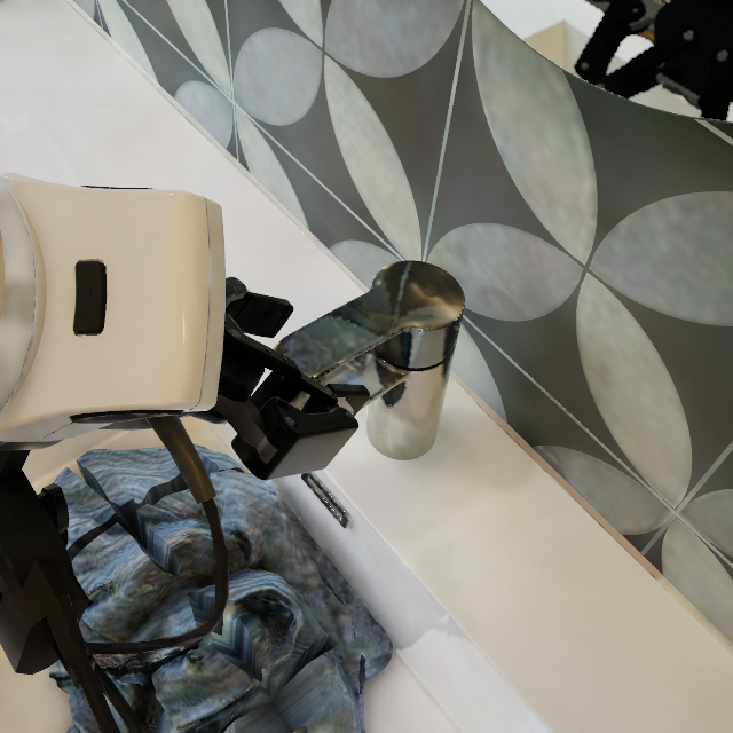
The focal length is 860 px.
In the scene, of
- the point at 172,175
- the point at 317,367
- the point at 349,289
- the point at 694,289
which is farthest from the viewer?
the point at 172,175

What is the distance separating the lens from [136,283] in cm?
24.7

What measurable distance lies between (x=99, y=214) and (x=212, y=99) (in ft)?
1.621

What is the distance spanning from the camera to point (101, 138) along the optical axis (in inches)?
29.33

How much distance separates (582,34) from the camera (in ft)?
1.201

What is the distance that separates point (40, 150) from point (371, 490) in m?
0.417

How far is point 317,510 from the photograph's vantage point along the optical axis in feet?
2.037

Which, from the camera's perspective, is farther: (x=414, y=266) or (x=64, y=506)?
(x=414, y=266)

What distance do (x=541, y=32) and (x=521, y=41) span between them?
2.8cm

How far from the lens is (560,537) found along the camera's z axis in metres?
0.559

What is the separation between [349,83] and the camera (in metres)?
0.541

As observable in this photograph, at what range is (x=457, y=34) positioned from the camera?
44.2cm

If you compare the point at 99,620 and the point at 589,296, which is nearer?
the point at 589,296

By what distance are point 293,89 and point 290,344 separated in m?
0.240

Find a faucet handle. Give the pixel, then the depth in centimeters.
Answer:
[403, 294], 46.9 centimeters

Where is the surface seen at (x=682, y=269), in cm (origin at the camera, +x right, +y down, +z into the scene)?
(14.7, -4.5, 40.3)

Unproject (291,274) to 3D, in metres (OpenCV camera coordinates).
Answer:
(-0.058, -0.072, 0.671)

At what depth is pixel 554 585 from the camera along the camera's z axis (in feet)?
1.771
